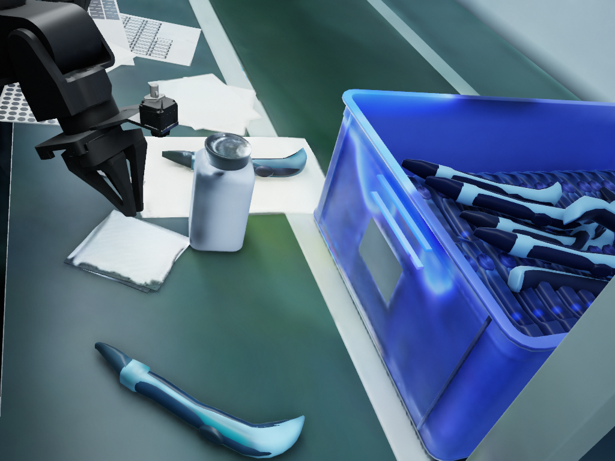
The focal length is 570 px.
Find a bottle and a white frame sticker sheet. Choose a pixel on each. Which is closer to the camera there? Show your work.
Bottle: pixel (217, 229), depth ≈ 62.1 cm
White frame sticker sheet: pixel (141, 35), depth ≈ 101.8 cm
Compare the depths: 62.1 < 101.8
Closer: bottle
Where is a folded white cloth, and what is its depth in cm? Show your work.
Position in the image: (143, 246)
Edges: (88, 235), (172, 266)
Apparent size = √((172 - 88)² + (266 - 235)²) = 90 px
True size ≈ 9.9 cm
Distance = focal length · true size / apparent size = 570 · 9.9 / 90 = 62.7 cm
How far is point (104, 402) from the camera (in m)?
0.479
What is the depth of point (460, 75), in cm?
121.3
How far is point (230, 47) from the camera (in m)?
1.072
